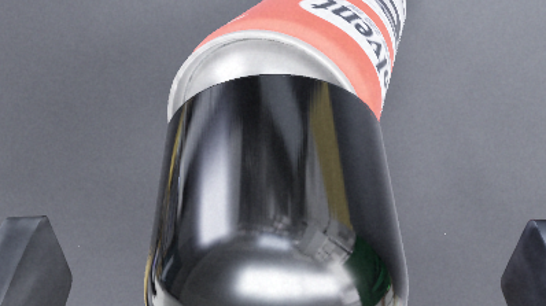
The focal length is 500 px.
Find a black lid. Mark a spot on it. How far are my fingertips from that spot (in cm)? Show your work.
Where the fingertips would meet: pixel (284, 191), depth: about 10.5 cm
Black lid: pixel (286, 268), depth: about 7.8 cm
Ahead = object depth - fingertip depth = 7.8 - 10.5 = -2.7 cm
Right of the fingertips: about 0.0 cm
Down from the fingertips: about 0.7 cm
Straight-line distance = sqrt(ahead^2 + right^2 + down^2) = sqrt((-2.7)^2 + 0.0^2 + 0.7^2) = 2.8 cm
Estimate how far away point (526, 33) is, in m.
0.227
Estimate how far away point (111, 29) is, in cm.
29.1
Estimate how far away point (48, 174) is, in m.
0.351
